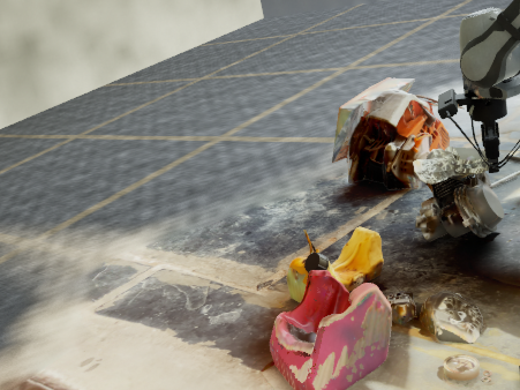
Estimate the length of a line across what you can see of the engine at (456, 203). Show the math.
Actual span ≈ 13.8 cm
Edges: (452, 177), (462, 235)
Span in pixels = √((462 − 452)² + (235 − 177)²) = 59 px
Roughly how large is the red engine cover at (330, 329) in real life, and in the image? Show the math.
Actual span ≈ 24.3 cm
Edges: (278, 369), (381, 290)
Span in pixels = √((381 − 278)² + (369 − 290)²) = 130 px
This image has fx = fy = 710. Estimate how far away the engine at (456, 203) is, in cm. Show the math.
Depth = focal length × actual span ÷ span in pixels = 710 × 13.8 ÷ 59 = 166.1 cm
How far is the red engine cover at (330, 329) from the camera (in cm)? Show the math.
Depth = focal length × actual span ÷ span in pixels = 710 × 24.3 ÷ 130 = 132.7 cm
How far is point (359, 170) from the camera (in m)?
2.115
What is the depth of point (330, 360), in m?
1.264
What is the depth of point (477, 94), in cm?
152.7
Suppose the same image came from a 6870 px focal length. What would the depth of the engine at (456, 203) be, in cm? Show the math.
Depth = focal length × actual span ÷ span in pixels = 6870 × 13.8 ÷ 59 = 1606.9 cm
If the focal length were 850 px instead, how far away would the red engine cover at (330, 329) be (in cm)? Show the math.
Depth = focal length × actual span ÷ span in pixels = 850 × 24.3 ÷ 130 = 158.9 cm
